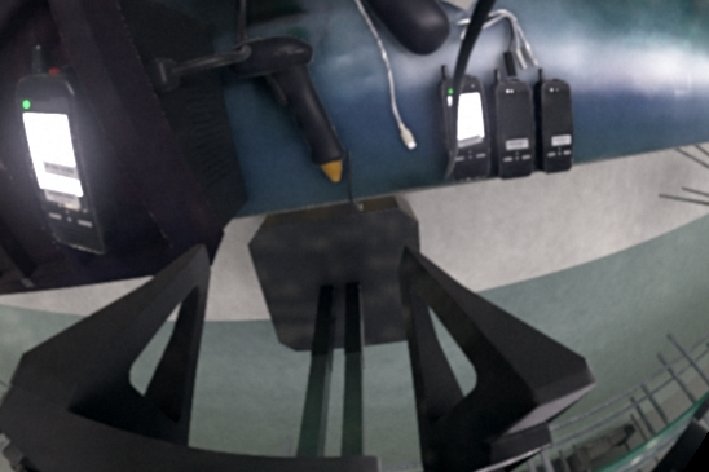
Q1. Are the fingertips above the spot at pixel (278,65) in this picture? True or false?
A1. False.

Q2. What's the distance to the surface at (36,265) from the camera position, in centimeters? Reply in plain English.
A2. The camera is separated from the surface at (36,265) by 24.5 cm.

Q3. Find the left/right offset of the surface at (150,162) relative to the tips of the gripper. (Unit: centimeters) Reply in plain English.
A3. The lateral shift required before the jaws line up with the surface at (150,162) is 8.4 cm left.

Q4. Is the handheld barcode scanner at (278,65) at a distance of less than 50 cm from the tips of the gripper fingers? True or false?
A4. True.

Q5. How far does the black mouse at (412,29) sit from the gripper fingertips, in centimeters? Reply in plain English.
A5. From the end effector fingertips to the black mouse at (412,29) it is 30.0 cm.

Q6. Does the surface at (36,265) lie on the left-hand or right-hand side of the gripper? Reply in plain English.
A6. Aligning the TCP with the surface at (36,265) requires a shift to the left.

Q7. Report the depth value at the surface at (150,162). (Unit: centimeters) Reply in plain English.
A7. The distance between the camera and the surface at (150,162) comes out to 15.6 cm.

